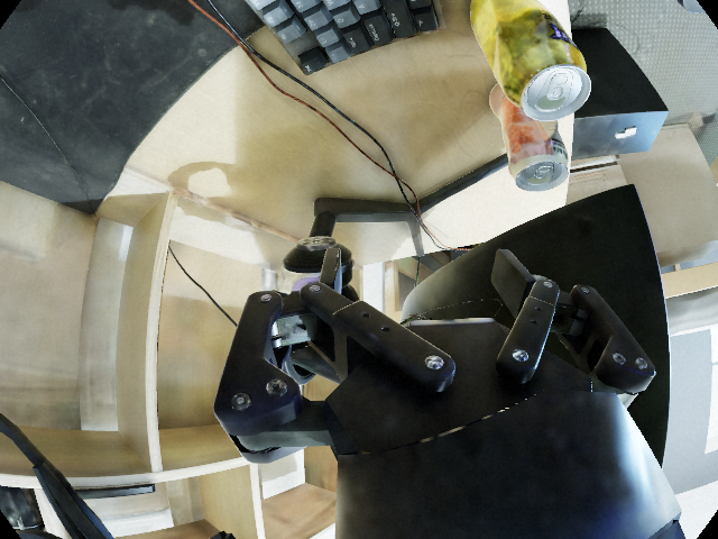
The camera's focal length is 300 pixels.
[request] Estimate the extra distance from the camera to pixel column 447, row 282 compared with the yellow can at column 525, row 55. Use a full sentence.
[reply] Pixel column 447, row 282 sits deeper in the scene than the yellow can at column 525, row 55, by 33.5 cm.
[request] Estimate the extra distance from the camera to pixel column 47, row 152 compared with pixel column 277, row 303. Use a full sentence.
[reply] Pixel column 47, row 152 sits deeper in the scene than pixel column 277, row 303, by 12.9 cm.
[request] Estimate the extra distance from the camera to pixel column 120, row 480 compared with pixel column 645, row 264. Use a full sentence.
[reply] Pixel column 120, row 480 sits deeper in the scene than pixel column 645, row 264, by 5.7 cm.
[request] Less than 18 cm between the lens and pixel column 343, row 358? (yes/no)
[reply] yes
